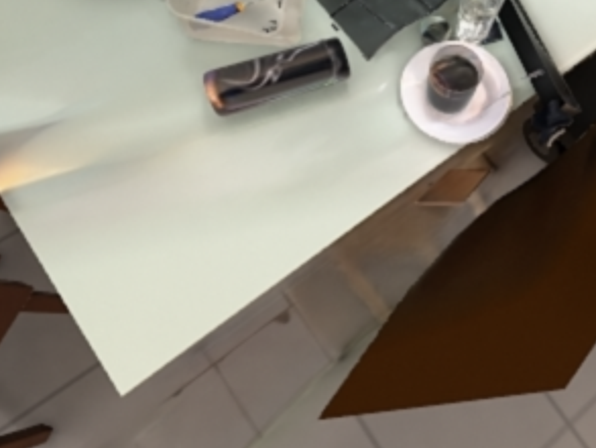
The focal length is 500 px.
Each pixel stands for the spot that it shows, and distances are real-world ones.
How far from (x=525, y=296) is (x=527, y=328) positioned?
2.46 inches

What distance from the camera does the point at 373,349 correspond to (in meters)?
0.992

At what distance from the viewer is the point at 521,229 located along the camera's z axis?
98.1 cm

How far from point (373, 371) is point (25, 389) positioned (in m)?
1.013

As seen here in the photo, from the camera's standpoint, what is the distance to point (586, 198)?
0.969 m

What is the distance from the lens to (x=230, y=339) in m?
1.536

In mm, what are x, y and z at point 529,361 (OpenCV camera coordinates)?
(462, 267, 939)

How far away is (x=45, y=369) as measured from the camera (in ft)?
5.251

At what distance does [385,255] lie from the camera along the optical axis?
1.506 metres

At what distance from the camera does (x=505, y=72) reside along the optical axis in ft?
2.486

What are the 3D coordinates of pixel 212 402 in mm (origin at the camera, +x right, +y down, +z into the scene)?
(-180, 448, 1514)

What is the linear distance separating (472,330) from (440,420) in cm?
54.4

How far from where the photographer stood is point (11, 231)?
1.692 m

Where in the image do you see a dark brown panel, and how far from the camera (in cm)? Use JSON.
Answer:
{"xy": [525, 284], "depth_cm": 96.2}
